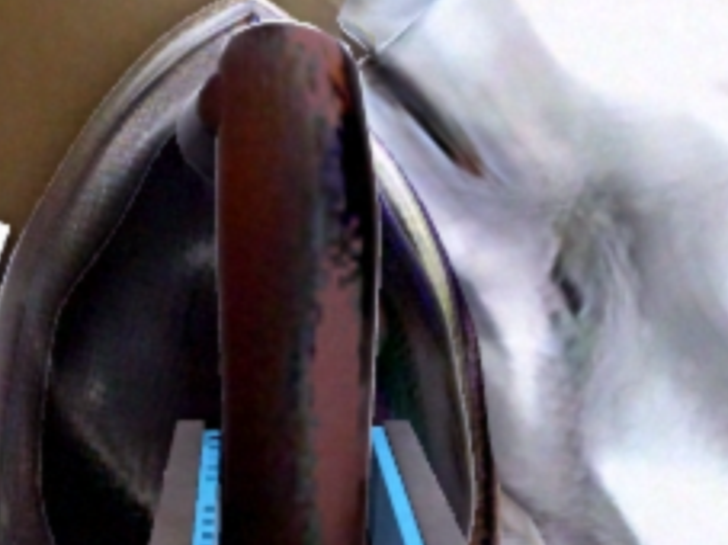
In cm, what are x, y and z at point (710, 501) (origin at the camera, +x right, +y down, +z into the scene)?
(9.3, 6.2, 25.5)

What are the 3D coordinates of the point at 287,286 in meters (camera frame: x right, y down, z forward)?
(-0.015, 0.002, 0.163)

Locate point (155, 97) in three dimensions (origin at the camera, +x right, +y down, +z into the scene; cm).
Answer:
(-6.0, -5.1, 23.5)

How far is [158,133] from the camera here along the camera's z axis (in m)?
0.230

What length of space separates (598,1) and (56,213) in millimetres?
163

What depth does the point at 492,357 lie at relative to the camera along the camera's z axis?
0.861 ft

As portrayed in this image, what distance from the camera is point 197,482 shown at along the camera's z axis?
0.156 meters

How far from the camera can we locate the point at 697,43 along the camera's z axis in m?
0.228

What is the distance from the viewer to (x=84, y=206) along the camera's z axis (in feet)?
0.750

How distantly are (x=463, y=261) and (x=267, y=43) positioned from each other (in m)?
0.116

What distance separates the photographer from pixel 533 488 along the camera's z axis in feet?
0.858

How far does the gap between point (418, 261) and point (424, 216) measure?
0.017 m

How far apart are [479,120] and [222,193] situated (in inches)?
4.76

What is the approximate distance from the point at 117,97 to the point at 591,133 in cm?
13.4

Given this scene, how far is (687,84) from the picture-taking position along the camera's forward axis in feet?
0.734

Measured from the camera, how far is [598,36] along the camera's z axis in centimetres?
23.1

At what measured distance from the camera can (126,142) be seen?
0.230 m
